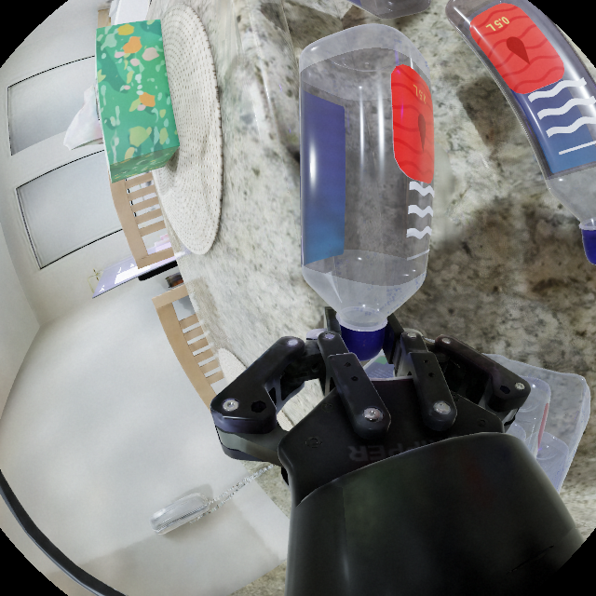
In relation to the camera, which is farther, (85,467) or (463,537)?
(85,467)

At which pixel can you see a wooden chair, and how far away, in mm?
(133,233), 741 mm

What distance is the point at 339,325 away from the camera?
0.143 metres

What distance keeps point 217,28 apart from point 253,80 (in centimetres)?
8.5

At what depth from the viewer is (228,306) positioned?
0.367 m

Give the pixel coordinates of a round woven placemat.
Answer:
(182, 188)

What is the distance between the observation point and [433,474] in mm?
34

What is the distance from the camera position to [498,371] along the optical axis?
0.090 m

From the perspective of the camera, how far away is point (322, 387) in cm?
12.3

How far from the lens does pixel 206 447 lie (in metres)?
0.802

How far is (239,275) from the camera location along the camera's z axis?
282 millimetres

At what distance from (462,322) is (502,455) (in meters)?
0.221

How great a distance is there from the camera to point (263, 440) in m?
0.078

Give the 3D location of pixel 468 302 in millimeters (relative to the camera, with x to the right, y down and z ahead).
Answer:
(159, 4, 205)

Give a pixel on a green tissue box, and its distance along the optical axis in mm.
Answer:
(140, 53), 182 mm

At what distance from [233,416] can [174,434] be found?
105.3cm

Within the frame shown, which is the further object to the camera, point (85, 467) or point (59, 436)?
point (59, 436)

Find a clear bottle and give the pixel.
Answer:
[376, 116]

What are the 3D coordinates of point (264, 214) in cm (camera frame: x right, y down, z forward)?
(-2.6, -6.5, 19.3)

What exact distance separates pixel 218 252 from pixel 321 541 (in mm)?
311

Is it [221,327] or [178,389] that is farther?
[178,389]
